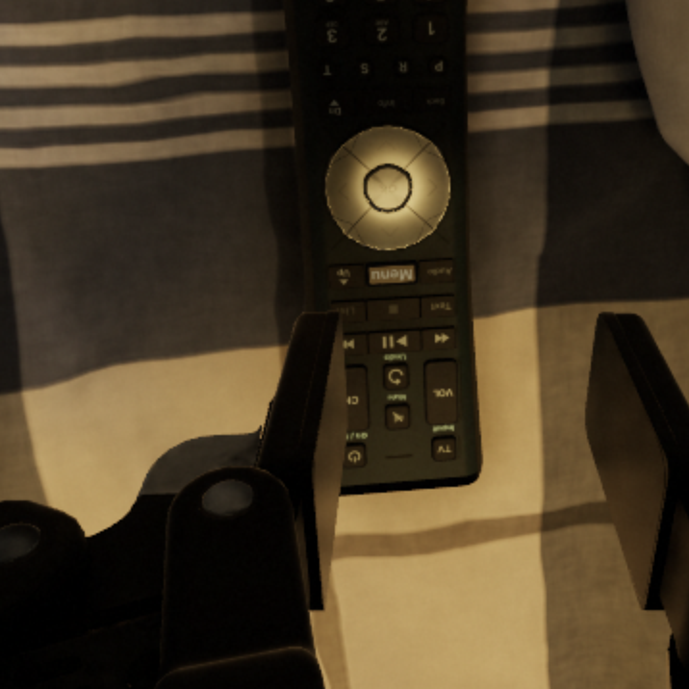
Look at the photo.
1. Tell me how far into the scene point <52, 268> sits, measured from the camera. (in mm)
That's 230 mm.
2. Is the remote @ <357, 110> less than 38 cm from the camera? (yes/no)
yes
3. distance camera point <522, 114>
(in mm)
218 mm or so.
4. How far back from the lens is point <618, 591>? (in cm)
About 28.5 cm.
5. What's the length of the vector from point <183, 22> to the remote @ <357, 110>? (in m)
0.056 m or so.
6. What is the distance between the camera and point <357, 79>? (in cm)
20.0 cm from the camera.
